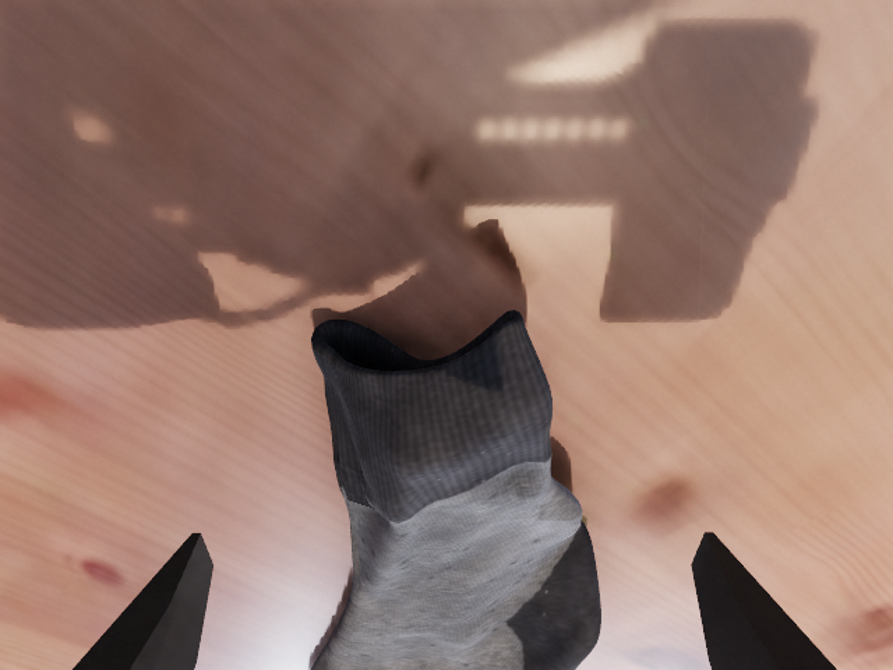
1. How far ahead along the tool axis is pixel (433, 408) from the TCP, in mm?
28 millimetres.
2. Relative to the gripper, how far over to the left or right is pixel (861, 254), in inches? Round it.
Right: 4 inches.
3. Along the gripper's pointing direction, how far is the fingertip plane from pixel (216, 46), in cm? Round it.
6 centimetres.
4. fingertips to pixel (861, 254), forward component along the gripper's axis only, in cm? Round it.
6 centimetres.
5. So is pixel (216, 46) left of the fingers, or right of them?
Left.
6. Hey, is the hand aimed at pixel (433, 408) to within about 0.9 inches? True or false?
True.
